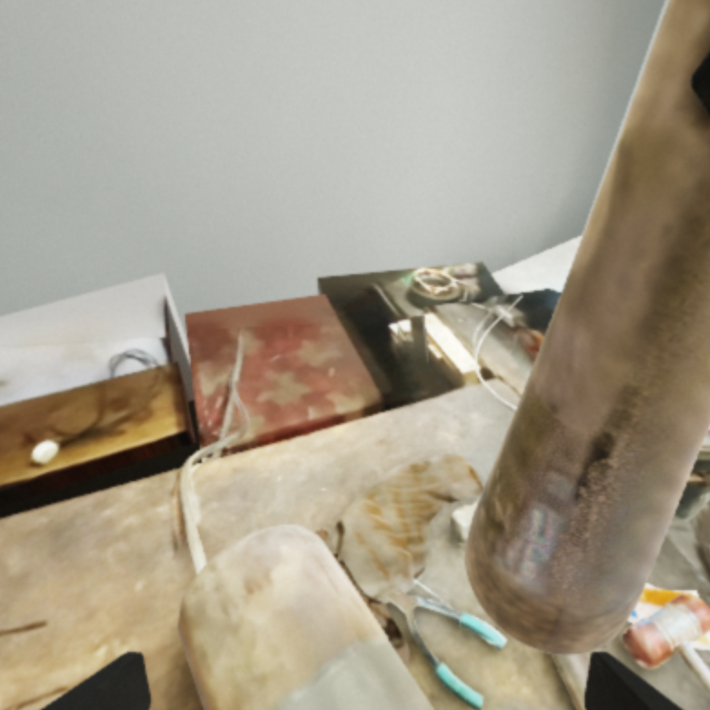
How far is the fingertip position from the teal handled pliers @ column 440, row 670? Reply in plain English. Approximately 357 mm.
How far are the pincers' tips from the large cylinder @ column 275, row 674? Reply in plain English. The gap is 234 mm.
Looking at the gripper, is the red headed mallet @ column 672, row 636 off to its left or its right? Reply in plain English. My answer: right.
Looking down from my wrist, is the surface at column 500, row 458 off to my left? No.
